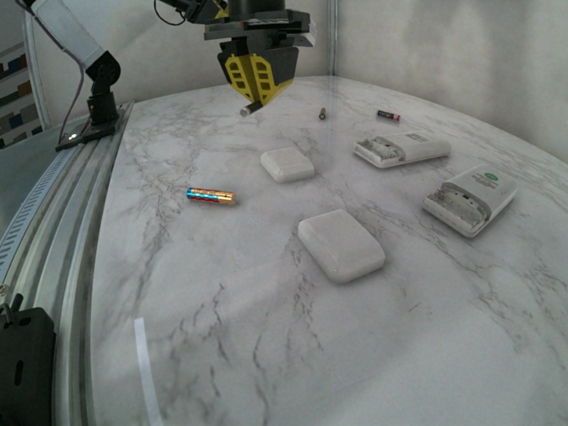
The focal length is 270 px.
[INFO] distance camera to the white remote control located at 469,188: 19.5 centimetres
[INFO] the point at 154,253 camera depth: 17.2 centimetres
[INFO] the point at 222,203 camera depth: 21.6 centimetres
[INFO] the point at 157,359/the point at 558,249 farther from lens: The point at 558,249
